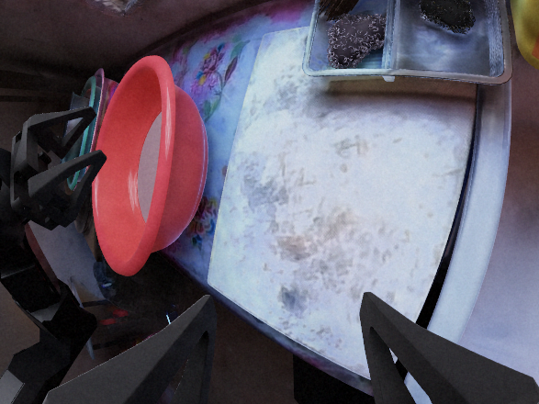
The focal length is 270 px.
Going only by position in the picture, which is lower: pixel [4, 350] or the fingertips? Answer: pixel [4, 350]
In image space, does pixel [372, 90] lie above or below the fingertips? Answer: above
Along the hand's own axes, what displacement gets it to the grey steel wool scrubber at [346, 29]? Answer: right 65 mm, up 152 mm, forward 206 mm
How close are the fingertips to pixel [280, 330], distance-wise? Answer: 234 mm
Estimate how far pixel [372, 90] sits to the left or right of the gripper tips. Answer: right 91 mm
